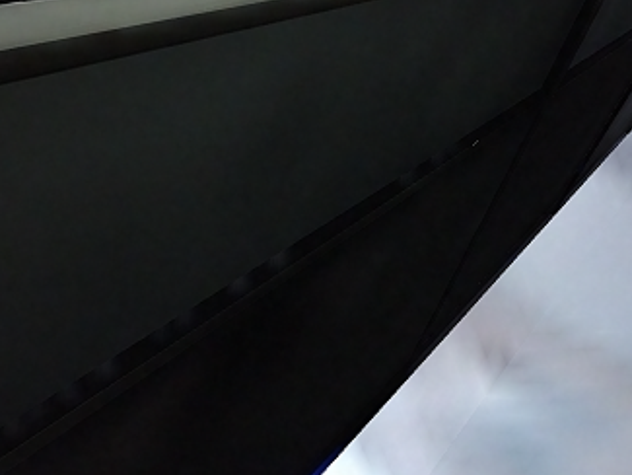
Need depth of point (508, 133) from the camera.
approximately 96.9 cm

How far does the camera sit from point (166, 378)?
approximately 47.5 cm

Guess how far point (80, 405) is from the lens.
approximately 39.0 cm

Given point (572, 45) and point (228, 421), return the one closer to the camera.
point (228, 421)

